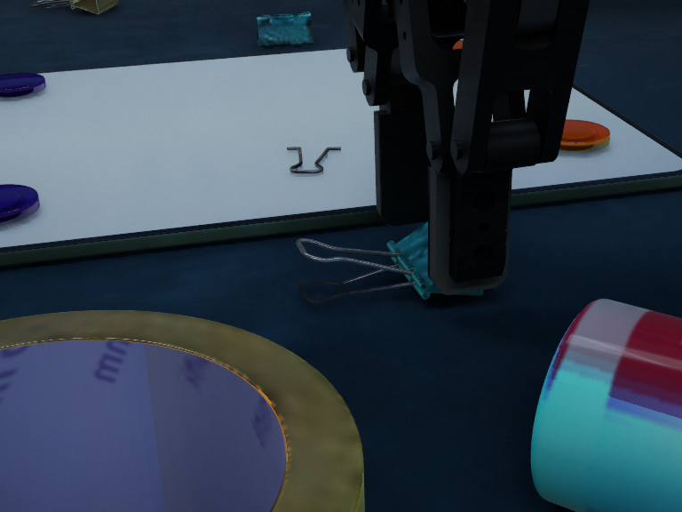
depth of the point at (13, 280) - 33.5 cm
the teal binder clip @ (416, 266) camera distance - 31.9 cm
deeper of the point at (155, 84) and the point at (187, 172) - the point at (155, 84)
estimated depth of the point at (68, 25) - 66.7 cm
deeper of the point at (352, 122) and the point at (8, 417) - the point at (352, 122)
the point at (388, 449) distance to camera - 24.6 cm
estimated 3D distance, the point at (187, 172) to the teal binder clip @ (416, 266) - 12.2 cm
